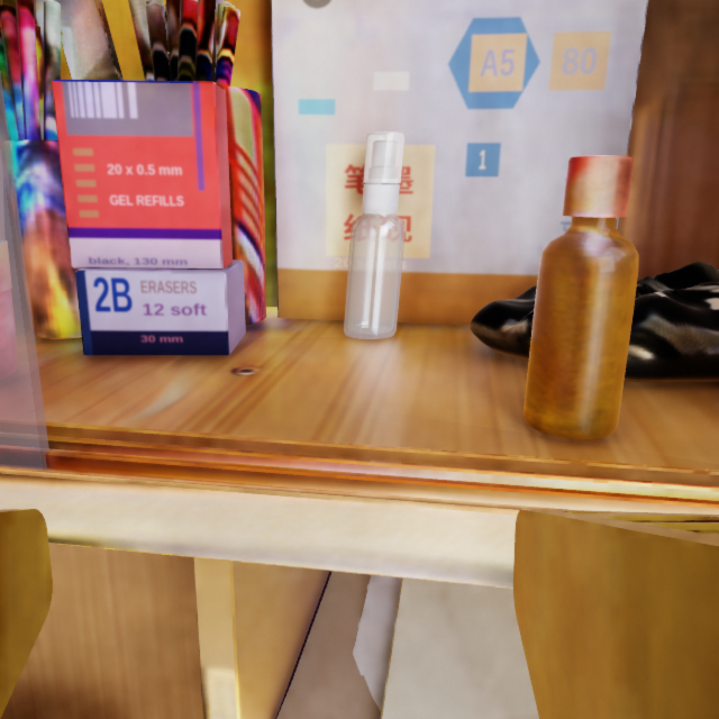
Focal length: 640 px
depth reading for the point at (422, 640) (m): 0.394
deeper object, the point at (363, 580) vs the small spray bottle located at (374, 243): point at (363, 580)
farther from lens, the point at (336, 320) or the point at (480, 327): point at (336, 320)
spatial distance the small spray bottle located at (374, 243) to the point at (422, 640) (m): 0.243
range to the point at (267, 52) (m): 0.400
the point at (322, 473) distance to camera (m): 0.179
